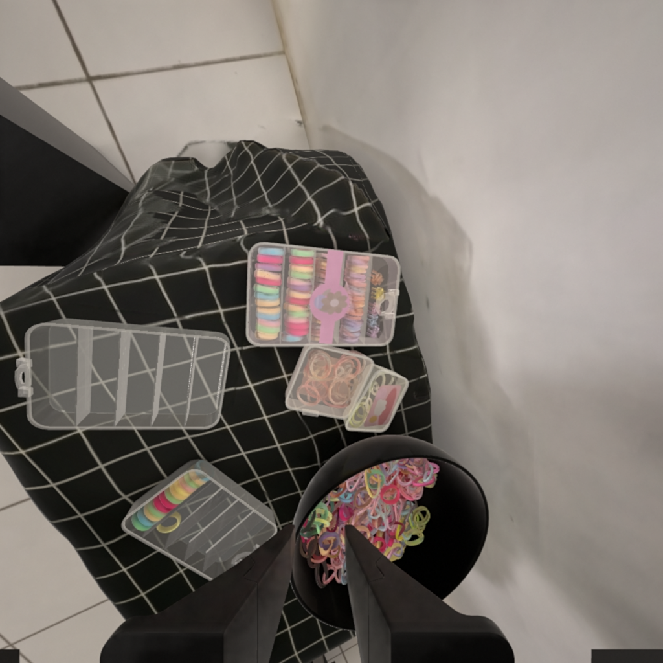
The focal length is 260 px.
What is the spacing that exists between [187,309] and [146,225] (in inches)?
4.14

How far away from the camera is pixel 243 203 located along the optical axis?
287 millimetres

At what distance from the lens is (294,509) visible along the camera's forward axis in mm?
290

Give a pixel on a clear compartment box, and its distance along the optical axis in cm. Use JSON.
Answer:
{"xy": [210, 530], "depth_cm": 25.5}

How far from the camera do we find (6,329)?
0.586 feet

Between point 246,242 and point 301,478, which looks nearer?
point 246,242

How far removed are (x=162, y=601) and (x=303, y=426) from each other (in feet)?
0.728

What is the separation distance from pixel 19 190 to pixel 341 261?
285 mm

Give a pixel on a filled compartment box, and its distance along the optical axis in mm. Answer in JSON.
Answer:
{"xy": [318, 285], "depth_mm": 204}

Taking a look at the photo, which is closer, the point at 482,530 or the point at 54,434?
the point at 54,434

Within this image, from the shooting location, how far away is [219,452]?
0.246 metres

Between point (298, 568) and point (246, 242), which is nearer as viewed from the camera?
point (246, 242)

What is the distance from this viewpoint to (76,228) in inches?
12.84

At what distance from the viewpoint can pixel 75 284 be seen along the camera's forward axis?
18.1cm

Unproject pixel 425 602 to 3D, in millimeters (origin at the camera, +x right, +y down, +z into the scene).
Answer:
(25, 73, 71)

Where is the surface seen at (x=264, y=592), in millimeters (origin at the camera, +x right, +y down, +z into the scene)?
(-22, 85, 86)

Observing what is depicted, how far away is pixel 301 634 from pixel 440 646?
15.48 inches

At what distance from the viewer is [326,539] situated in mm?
255

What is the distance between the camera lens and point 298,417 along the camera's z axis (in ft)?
0.833
